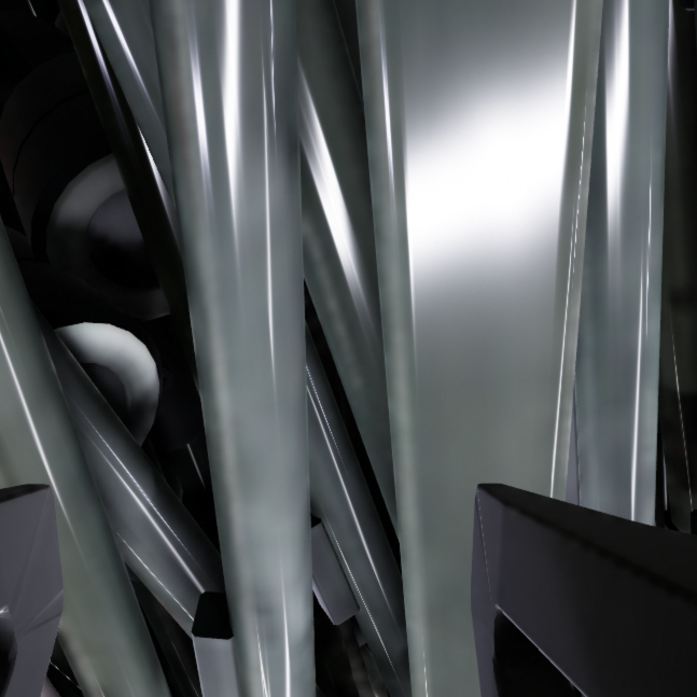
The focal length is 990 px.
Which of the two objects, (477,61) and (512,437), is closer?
(477,61)

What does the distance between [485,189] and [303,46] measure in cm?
4.2

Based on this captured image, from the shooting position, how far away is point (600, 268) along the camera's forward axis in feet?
0.536

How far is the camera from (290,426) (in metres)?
0.158

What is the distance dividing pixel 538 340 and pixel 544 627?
0.228 ft

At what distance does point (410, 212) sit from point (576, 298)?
0.027 m

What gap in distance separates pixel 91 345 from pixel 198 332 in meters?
0.075

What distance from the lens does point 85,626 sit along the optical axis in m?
0.205

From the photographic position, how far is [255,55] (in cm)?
11.5

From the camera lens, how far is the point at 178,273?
0.230 m

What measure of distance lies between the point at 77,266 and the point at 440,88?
14.3 cm

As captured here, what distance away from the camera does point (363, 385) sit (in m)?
0.186

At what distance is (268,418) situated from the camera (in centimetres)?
15.4

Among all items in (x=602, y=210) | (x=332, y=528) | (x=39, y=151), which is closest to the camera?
(x=602, y=210)

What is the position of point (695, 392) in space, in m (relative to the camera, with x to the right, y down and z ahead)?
(0.096, 0.012, 0.274)

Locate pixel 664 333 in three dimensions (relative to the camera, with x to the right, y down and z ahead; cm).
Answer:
(8.4, -0.4, 26.3)

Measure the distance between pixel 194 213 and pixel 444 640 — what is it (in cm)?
9.3

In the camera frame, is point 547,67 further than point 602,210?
No

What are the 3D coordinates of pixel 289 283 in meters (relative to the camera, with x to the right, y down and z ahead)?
(-0.008, -0.009, 0.140)

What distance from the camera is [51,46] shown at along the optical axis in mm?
384

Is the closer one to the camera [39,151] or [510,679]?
[510,679]

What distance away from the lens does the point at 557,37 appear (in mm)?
108

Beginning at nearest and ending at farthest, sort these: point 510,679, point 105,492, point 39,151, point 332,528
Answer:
point 510,679 < point 105,492 < point 39,151 < point 332,528
